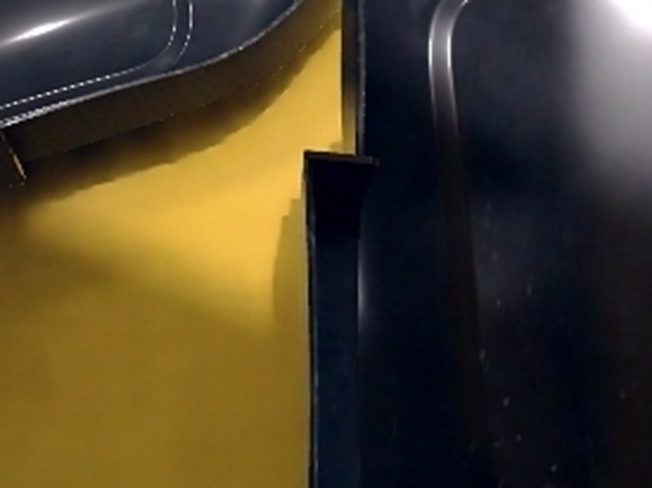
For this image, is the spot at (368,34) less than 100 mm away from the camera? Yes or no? No
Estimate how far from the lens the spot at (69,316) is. Close to 294 mm.
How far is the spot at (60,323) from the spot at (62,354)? 12 mm
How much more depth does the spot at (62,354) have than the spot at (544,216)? The spot at (62,354) is farther by 77 mm.
